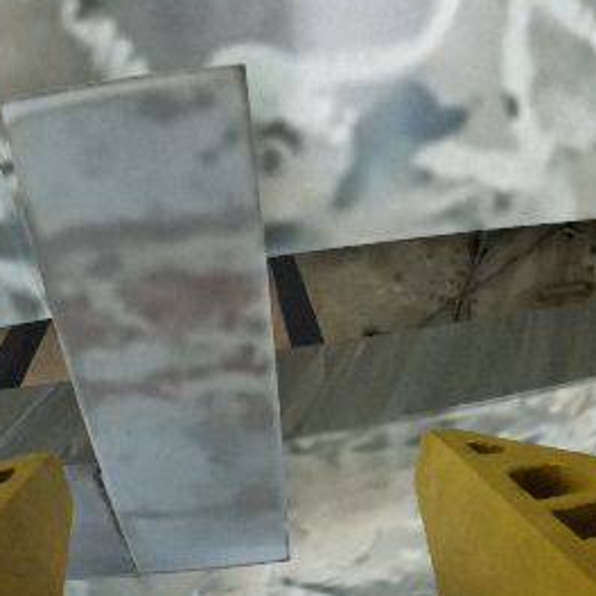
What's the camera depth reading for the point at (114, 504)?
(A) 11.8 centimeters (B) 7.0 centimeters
(A) 11.8 centimeters
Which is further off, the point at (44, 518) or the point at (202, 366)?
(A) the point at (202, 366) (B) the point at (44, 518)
(A) the point at (202, 366)
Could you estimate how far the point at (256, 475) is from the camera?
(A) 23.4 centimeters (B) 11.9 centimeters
(B) 11.9 centimeters
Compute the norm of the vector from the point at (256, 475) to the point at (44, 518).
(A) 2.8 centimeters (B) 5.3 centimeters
(B) 5.3 centimeters
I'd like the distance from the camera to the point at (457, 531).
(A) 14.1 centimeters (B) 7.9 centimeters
(B) 7.9 centimeters
